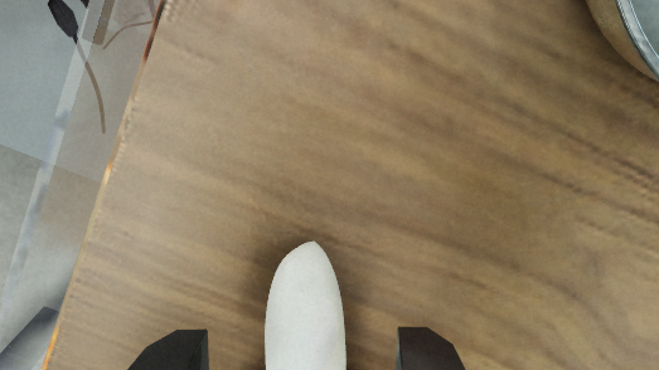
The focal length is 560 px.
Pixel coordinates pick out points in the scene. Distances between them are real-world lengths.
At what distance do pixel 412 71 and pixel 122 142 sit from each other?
3.19 inches

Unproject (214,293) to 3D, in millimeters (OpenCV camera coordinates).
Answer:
(-35, 33, 167)

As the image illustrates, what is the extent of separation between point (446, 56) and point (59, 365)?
0.150 meters

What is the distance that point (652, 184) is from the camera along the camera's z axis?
15.8cm

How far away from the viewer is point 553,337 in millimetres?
173

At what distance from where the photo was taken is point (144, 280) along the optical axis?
0.544 feet

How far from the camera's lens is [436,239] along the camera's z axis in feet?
0.534

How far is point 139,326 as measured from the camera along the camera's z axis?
171 mm

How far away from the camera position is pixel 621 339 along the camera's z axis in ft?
0.571

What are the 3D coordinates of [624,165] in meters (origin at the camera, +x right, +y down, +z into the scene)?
(0.083, -0.005, 0.157)

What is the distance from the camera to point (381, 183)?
0.516 feet

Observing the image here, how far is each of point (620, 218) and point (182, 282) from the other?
13.0 centimetres

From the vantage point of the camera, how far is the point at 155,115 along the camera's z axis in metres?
0.151

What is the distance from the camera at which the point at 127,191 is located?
0.157m

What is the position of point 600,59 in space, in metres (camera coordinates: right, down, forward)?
(0.072, -0.033, 0.148)

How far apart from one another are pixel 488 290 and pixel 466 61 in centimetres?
6.9
